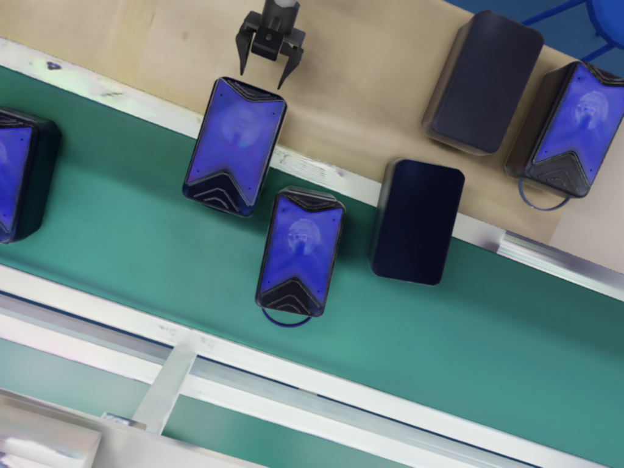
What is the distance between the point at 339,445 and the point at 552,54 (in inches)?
37.86

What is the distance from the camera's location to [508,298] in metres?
1.004

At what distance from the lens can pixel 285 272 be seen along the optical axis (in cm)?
85.9

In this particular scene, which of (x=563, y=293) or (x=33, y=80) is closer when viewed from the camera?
(x=33, y=80)

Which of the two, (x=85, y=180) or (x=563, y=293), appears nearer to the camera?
(x=85, y=180)

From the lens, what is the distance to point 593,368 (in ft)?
3.424

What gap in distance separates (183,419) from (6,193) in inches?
23.19

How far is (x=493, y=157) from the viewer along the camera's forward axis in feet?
3.113

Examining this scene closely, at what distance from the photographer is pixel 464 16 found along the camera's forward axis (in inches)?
35.37

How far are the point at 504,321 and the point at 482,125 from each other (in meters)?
0.450

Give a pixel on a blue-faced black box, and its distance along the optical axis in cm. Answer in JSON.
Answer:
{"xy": [239, 156], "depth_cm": 81.8}

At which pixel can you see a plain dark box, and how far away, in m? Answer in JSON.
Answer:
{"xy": [478, 114], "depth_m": 0.831}

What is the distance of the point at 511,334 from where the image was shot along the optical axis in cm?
101.9

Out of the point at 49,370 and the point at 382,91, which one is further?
the point at 49,370

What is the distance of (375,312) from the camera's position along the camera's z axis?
0.994 metres

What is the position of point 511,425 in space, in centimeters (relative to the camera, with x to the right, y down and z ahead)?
(46.6, 44.6, 105.7)

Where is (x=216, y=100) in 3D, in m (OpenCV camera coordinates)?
(-0.169, -0.236, 0.801)

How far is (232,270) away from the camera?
0.961m

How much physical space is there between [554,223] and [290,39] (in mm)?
675
